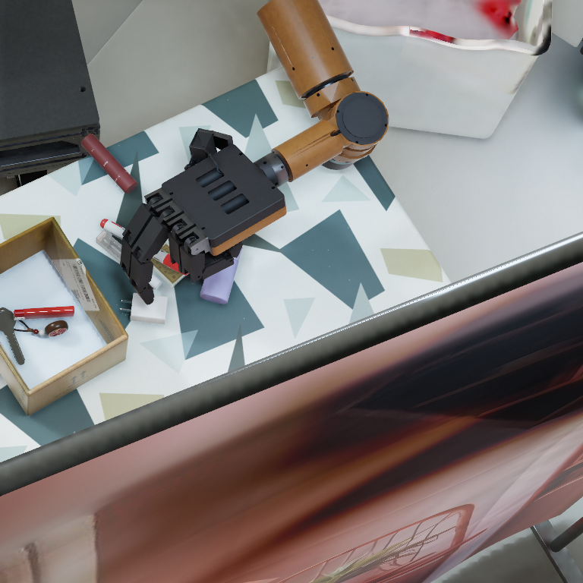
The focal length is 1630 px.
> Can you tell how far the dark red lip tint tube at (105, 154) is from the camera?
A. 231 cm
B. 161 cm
A.
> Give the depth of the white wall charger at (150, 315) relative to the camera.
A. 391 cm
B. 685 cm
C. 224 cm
C.
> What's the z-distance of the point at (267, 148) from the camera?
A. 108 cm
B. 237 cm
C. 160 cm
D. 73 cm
B.
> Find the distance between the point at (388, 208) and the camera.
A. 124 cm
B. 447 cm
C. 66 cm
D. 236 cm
D.
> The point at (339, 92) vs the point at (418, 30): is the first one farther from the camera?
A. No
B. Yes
A.
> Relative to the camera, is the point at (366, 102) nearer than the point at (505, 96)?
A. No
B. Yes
B.
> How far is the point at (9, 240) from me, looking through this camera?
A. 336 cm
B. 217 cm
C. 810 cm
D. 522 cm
B.
